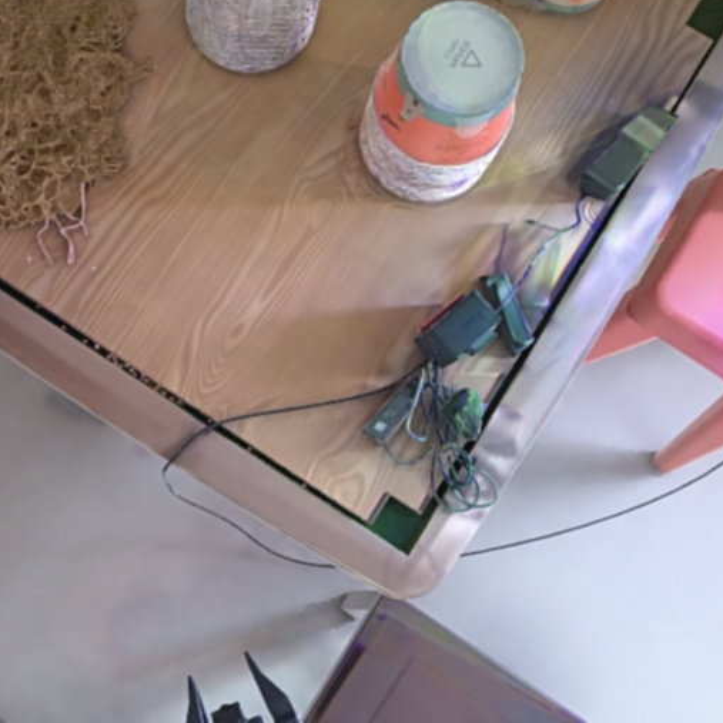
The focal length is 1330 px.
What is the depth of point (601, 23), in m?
1.69
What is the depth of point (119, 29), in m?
1.69
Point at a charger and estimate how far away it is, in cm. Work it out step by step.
Pixel: (459, 317)
Edges: (441, 309), (477, 353)
Size in pixels = √((477 - 441)² + (353 - 309)²) = 57 px
Actual size ≈ 6.7 cm
Distance = focal length · actual size / size in pixels = 1330 · 6.7 / 57 = 156.3 cm
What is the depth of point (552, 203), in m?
1.64
